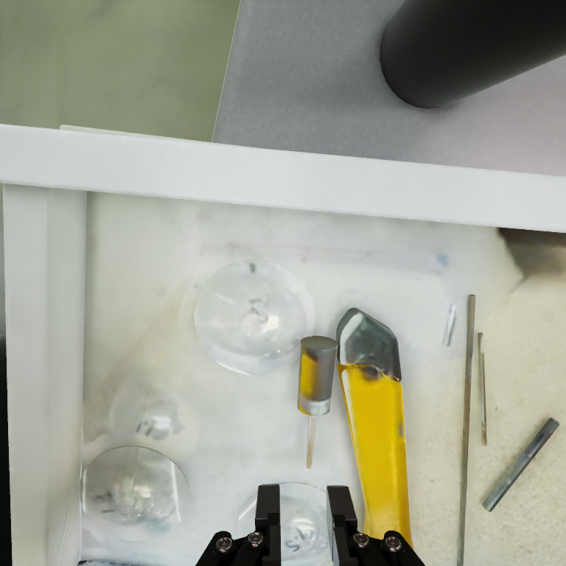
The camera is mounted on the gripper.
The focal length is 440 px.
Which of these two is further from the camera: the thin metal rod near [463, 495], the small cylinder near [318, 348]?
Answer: thin metal rod
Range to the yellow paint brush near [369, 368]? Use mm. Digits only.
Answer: 177
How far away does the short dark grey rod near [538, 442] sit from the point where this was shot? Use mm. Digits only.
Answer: 192
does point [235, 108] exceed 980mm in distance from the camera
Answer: No.
